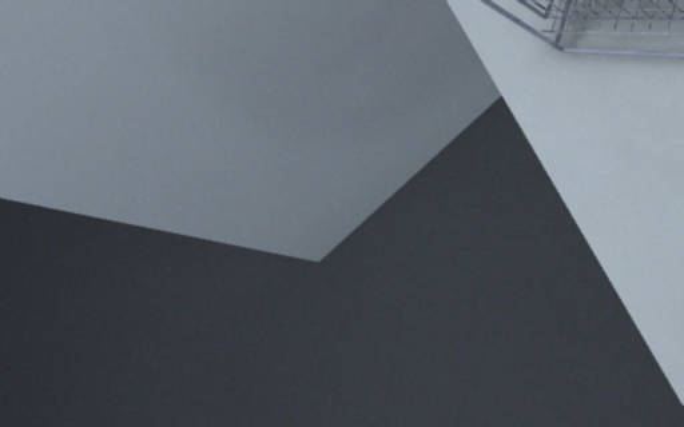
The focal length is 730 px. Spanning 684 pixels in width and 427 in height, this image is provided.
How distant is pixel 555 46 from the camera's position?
568 mm

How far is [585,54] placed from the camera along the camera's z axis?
1.842ft

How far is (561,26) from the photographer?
56.9 centimetres

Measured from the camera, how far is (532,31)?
54.7 centimetres

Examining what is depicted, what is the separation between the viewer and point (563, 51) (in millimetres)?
574

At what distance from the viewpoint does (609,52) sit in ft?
1.786
